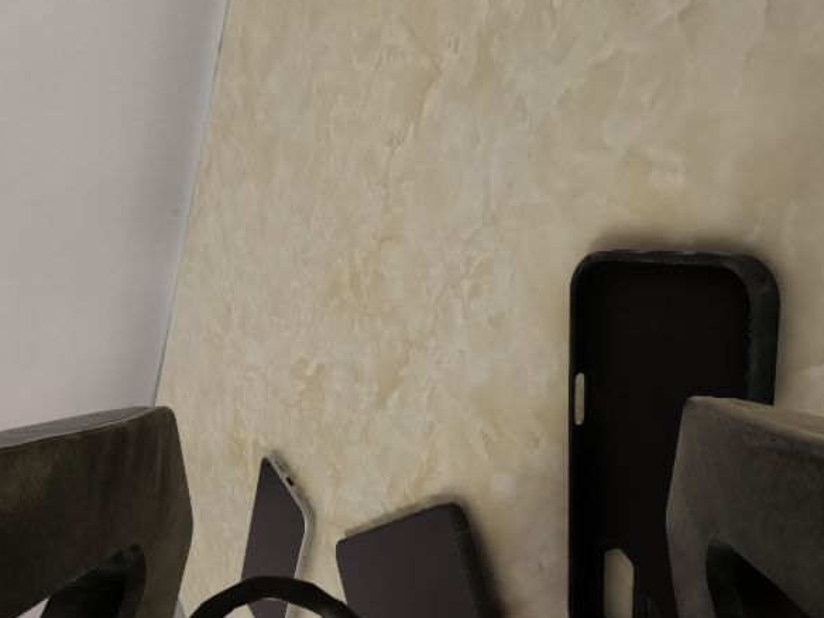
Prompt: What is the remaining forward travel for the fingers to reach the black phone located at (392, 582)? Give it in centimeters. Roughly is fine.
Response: 28 centimeters

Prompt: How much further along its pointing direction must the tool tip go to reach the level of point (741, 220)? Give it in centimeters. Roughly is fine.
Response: 18 centimeters

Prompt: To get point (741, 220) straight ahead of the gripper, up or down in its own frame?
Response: down

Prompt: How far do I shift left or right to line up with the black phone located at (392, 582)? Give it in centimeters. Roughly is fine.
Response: 3 centimeters to the left

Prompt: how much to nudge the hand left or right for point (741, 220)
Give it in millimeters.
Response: 89 millimeters to the right

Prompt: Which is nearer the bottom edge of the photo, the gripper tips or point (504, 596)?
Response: point (504, 596)

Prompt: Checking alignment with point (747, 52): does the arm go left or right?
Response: right

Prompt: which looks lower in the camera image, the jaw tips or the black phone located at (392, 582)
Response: the black phone located at (392, 582)

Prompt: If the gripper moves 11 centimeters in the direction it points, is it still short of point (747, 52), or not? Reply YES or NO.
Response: YES

